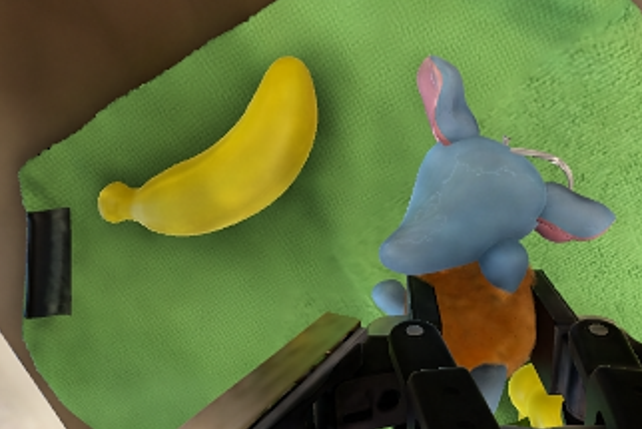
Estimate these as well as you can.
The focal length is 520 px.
### i need the depth for the yellow banana at x=262, y=166
In inches, please.
around 7.1 inches

### Which way should the end effector shift to line up with the yellow banana at x=262, y=166, left or right?
left

### Gripper vs the yellow banana at x=262, y=166 in the camera picture: move up or move down to point straight at it?
up

